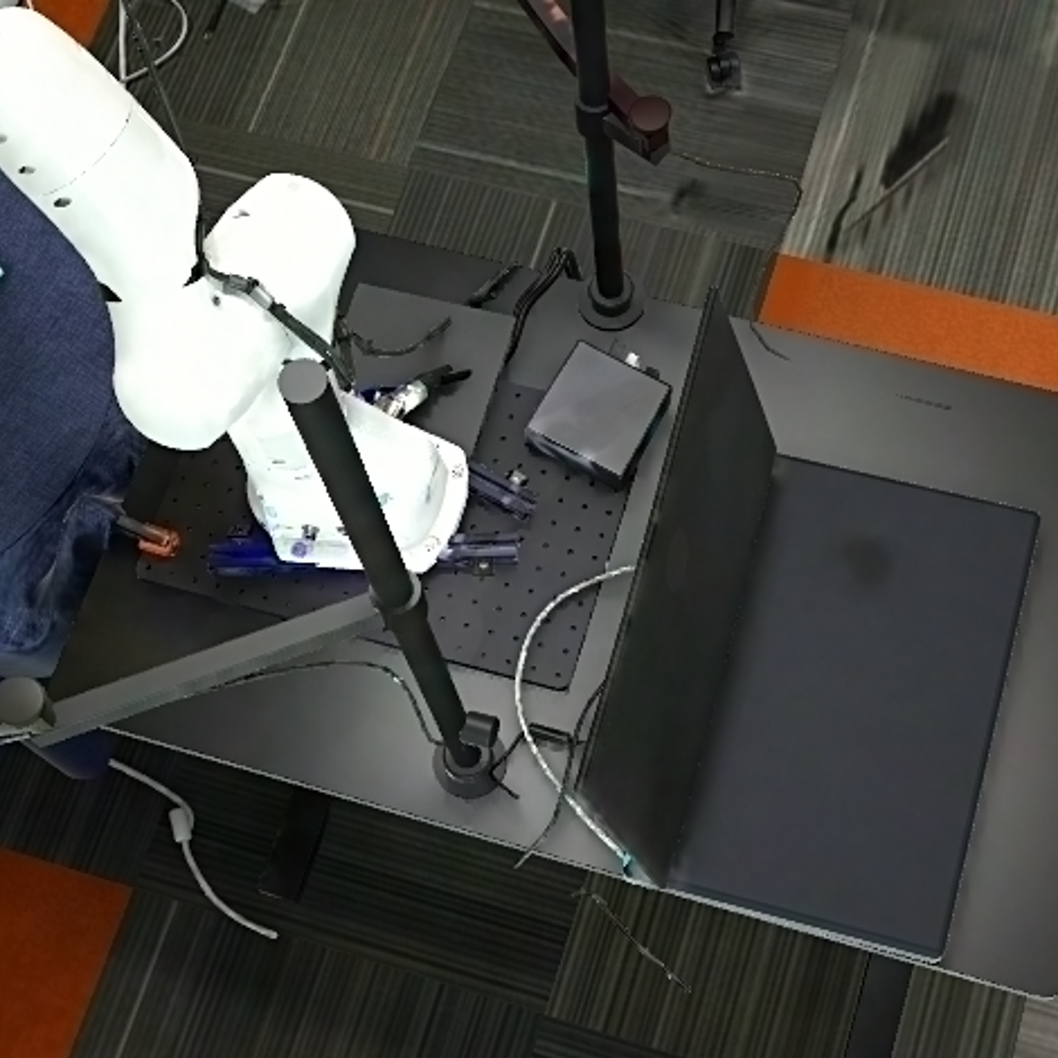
**Question:** Estimate the mini desktop computer at (615, 426)'s real width, not how big it looks in the image.
**Answer:** Close to 12 centimetres.

**Question:** How far off is the open laptop computer at (773, 793) from whoever took this picture?
**Answer:** It's about 163 centimetres away.

**Question:** Roughly how far is the open laptop computer at (773, 793) from the mini desktop computer at (615, 426) in the actual scene?
**Answer:** I get 40 centimetres.

